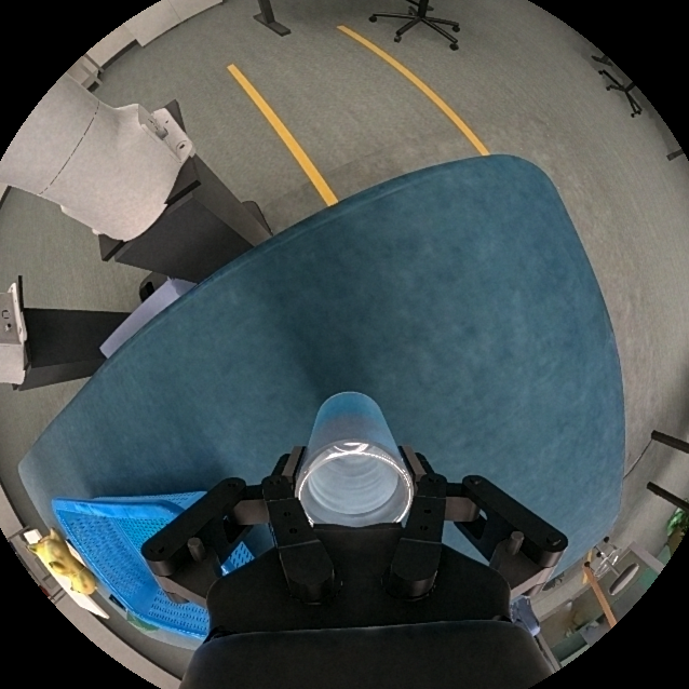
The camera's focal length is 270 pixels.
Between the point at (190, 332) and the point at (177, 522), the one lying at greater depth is the point at (190, 332).
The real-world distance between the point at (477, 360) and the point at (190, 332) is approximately 0.29 m.
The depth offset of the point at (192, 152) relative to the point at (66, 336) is -0.16 m.
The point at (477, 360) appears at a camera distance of 0.24 m.
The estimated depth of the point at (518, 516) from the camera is 0.07 m.
